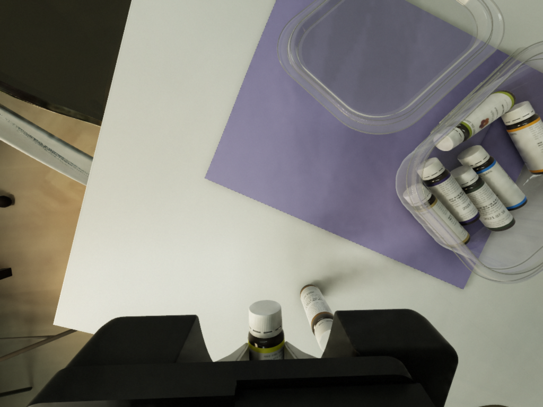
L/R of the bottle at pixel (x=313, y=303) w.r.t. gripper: Right.
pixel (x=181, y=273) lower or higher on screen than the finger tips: Higher.
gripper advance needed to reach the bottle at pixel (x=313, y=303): 5.9 cm.
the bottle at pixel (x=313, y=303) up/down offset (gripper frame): Down by 1.9 cm.
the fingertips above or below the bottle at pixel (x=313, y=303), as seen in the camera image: Below.
